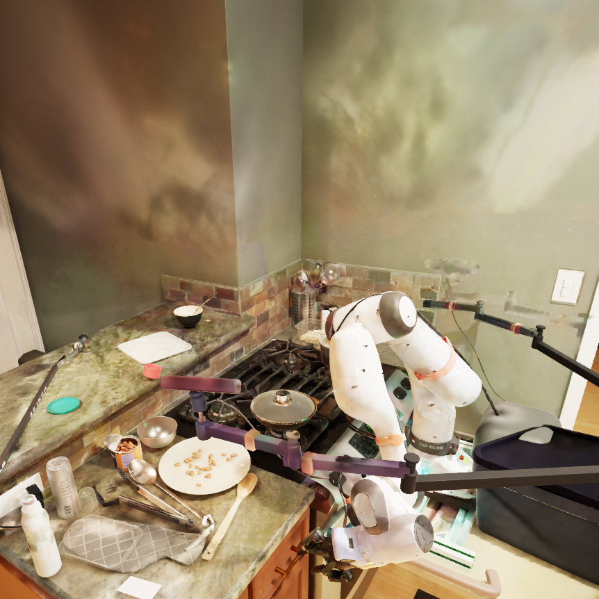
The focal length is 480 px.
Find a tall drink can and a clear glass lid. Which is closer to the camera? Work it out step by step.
Tall drink can: pixel (64, 490), depth ≈ 115.2 cm
Clear glass lid: pixel (274, 402), depth ≈ 142.5 cm
Comparison: 115.2 < 142.5
Answer: tall drink can
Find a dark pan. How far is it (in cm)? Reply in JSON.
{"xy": [315, 399], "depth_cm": 148.1}
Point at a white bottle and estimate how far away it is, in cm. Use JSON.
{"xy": [40, 533], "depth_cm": 98.4}
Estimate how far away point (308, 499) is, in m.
1.227
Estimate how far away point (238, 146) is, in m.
1.706
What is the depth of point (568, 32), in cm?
145.3
